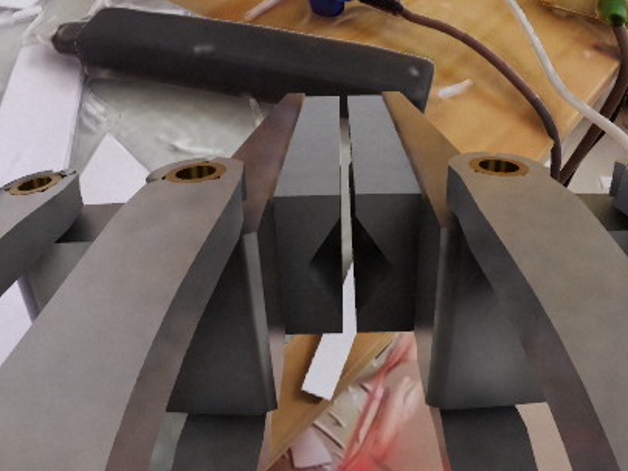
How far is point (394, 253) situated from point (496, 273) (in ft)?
0.090

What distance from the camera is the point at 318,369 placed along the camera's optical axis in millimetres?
139

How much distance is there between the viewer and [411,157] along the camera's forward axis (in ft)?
0.225

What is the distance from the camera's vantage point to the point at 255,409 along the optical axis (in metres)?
0.056

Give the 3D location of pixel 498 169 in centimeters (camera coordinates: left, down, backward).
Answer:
(-1.8, -0.7, -5.0)

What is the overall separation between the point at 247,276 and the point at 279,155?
0.026m

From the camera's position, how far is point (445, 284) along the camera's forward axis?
0.049 m

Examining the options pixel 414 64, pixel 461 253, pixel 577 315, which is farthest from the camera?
pixel 414 64

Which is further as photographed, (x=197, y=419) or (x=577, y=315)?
(x=197, y=419)

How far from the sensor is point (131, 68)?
0.632 feet

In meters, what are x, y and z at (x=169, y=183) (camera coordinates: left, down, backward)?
(0.013, -0.005, -0.047)

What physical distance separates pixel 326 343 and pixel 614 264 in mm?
117

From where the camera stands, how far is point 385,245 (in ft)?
0.203

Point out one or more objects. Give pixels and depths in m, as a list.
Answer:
- dark power cable (551, 129): 0.178 m

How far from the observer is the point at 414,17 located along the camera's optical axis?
0.659 ft

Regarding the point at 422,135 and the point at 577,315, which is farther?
the point at 422,135

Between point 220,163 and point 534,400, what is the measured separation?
0.043 metres

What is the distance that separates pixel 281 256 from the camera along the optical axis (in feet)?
0.206
